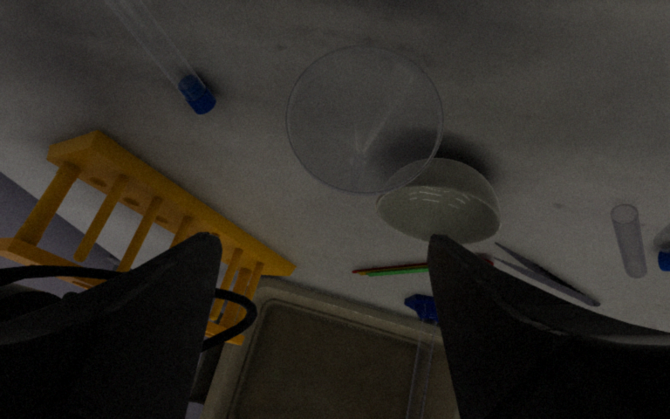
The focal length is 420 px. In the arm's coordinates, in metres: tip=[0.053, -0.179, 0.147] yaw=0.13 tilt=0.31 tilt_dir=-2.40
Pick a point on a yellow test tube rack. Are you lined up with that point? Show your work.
Yellow test tube rack: at (99, 161)
Where the gripper would land: (369, 70)
Error right in the image ~ -0.192 m
Error up in the image ~ -0.121 m
Image right, in the arm's axes = (cos(yaw), sin(yaw)) = (cos(0.13), sin(0.13)) = (0.992, 0.130)
Image up, in the arm's axes = (-sin(yaw), cos(yaw)) = (-0.130, 0.992)
Move = error right * image right + error up * image up = -0.192 * (0.992, 0.130) + (-0.121) * (-0.130, 0.992) = (-0.175, -0.145) m
New position = tip + move = (0.053, -0.179) + (-0.175, -0.145) = (-0.122, -0.324) m
Distance to move = sqrt((-0.175)**2 + (-0.145)**2) = 0.227 m
Lined up (within 0.02 m)? 0.227 >= 0.02, so no
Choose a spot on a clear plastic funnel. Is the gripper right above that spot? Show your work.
Clear plastic funnel: at (347, 99)
Where the gripper would land: (369, 70)
Error right in the image ~ -0.008 m
Error up in the image ~ -0.013 m
Image right, in the arm's axes = (cos(yaw), sin(yaw)) = (cos(0.13), sin(0.13)) = (0.992, 0.130)
Image up, in the arm's axes = (-sin(yaw), cos(yaw)) = (-0.130, 0.992)
Move = error right * image right + error up * image up = -0.008 * (0.992, 0.130) + (-0.013) * (-0.130, 0.992) = (-0.006, -0.014) m
New position = tip + move = (0.053, -0.179) + (-0.006, -0.014) = (0.047, -0.193) m
Distance to move = sqrt((-0.006)**2 + (-0.014)**2) = 0.015 m
Lined up (within 0.02 m)? 0.015 < 0.02, so yes
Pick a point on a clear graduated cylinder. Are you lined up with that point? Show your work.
Clear graduated cylinder: at (420, 373)
Where the gripper would land: (369, 70)
Error right in the image ~ 0.079 m
Error up in the image ~ -0.312 m
Image right, in the arm's axes = (cos(yaw), sin(yaw)) = (cos(0.13), sin(0.13)) = (0.992, 0.130)
Image up, in the arm's axes = (-sin(yaw), cos(yaw)) = (-0.130, 0.992)
Move = error right * image right + error up * image up = 0.079 * (0.992, 0.130) + (-0.312) * (-0.130, 0.992) = (0.119, -0.299) m
New position = tip + move = (0.053, -0.179) + (0.119, -0.299) = (0.172, -0.478) m
Distance to move = sqrt(0.119**2 + (-0.299)**2) = 0.322 m
Lined up (within 0.02 m)? 0.322 >= 0.02, so no
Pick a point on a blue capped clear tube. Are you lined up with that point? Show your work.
Blue capped clear tube: at (191, 90)
Where the gripper would land: (369, 70)
Error right in the image ~ -0.087 m
Error up in the image ~ -0.025 m
Image right, in the arm's axes = (cos(yaw), sin(yaw)) = (cos(0.13), sin(0.13)) = (0.992, 0.130)
Image up, in the arm's axes = (-sin(yaw), cos(yaw)) = (-0.130, 0.992)
Move = error right * image right + error up * image up = -0.087 * (0.992, 0.130) + (-0.025) * (-0.130, 0.992) = (-0.083, -0.036) m
New position = tip + move = (0.053, -0.179) + (-0.083, -0.036) = (-0.030, -0.215) m
Distance to move = sqrt((-0.083)**2 + (-0.036)**2) = 0.090 m
Lined up (within 0.02 m)? 0.090 >= 0.02, so no
